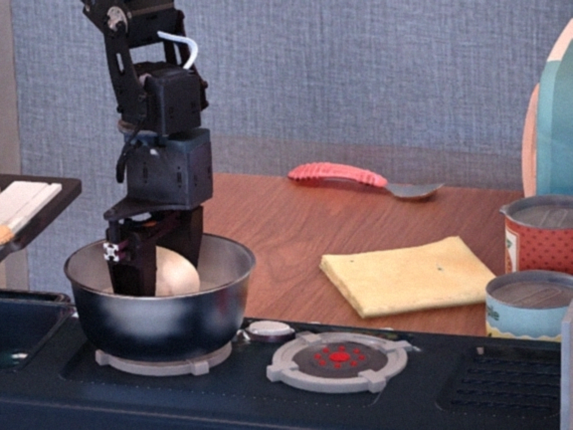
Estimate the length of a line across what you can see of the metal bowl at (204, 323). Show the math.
Actual size ≈ 10.6 cm
Edge pixels: (74, 303), (247, 294)
Apparent size = √((247 − 74)² + (303 − 294)²) = 173 px
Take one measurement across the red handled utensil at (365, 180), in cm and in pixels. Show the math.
Actual size ≈ 11.5 cm
Edge pixels: (294, 169), (435, 191)
Apparent size = √((435 − 294)² + (191 − 169)²) = 143 px
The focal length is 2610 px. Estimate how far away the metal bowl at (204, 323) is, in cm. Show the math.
Distance = focal length × actual size ÷ apparent size = 2610 × 10.6 ÷ 173 = 159.9 cm
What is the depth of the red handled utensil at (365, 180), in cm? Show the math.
Distance = focal length × actual size ÷ apparent size = 2610 × 11.5 ÷ 143 = 209.9 cm
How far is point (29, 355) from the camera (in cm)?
161.0
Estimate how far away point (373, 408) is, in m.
1.517
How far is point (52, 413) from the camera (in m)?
1.548
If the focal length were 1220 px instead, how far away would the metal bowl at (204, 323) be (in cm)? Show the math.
Distance = focal length × actual size ÷ apparent size = 1220 × 10.6 ÷ 173 = 74.8 cm
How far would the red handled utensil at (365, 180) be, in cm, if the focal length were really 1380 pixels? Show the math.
Distance = focal length × actual size ÷ apparent size = 1380 × 11.5 ÷ 143 = 111.0 cm
